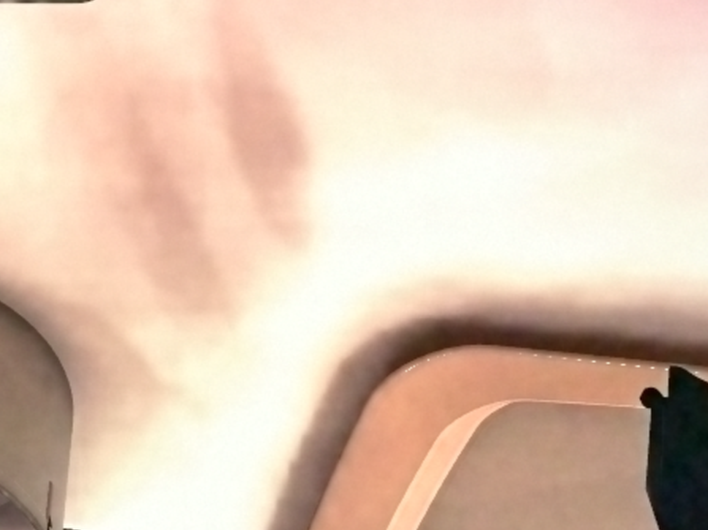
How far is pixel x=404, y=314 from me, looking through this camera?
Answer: 23.3 cm
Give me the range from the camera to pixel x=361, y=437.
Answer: 23.3 cm
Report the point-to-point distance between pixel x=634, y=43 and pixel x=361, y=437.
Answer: 7.1 cm
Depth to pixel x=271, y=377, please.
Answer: 23.9 cm
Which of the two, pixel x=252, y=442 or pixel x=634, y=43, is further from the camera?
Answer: pixel x=252, y=442
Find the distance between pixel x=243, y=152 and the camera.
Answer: 21.2 cm
